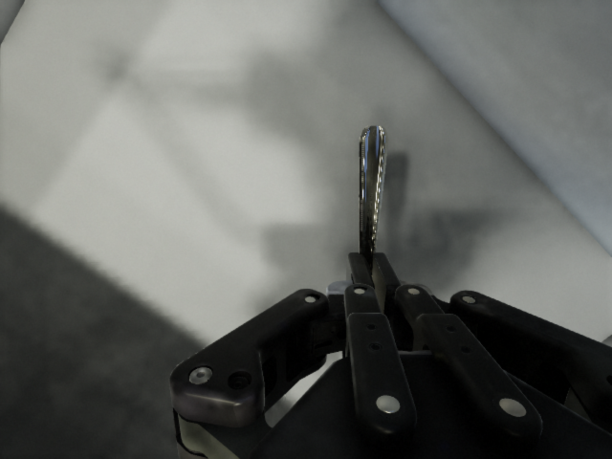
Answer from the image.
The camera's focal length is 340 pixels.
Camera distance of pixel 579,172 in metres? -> 0.160 metres
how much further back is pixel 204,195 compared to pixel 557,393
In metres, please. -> 0.099 metres
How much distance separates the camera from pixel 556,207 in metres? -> 0.208 metres
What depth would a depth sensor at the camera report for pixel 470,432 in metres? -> 0.072 metres
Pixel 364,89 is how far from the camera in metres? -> 0.187 metres
